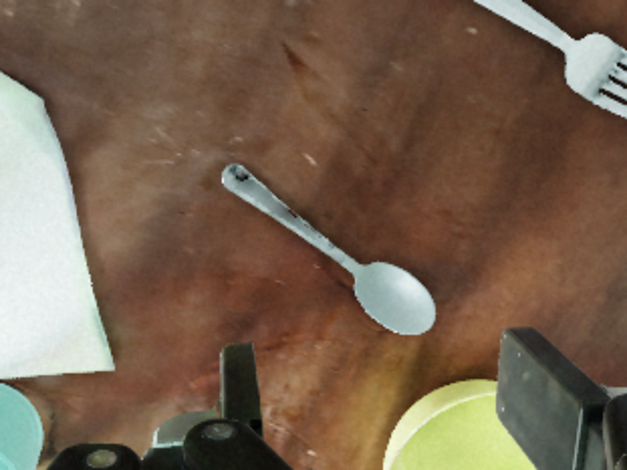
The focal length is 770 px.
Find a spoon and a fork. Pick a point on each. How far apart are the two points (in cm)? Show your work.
Spoon: pixel (371, 287), depth ≈ 41.5 cm
Fork: pixel (599, 53), depth ≈ 37.7 cm
Offset in the image plane ≈ 15.2 cm
Depth offset = 41.5 − 37.7 = 3.8 cm
Total distance = √(offset in the image plane² + depth offset²) = √(15.2² + 3.8²) = 15.7 cm
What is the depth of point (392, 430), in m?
0.445
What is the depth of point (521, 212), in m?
0.405
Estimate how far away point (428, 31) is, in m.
0.376
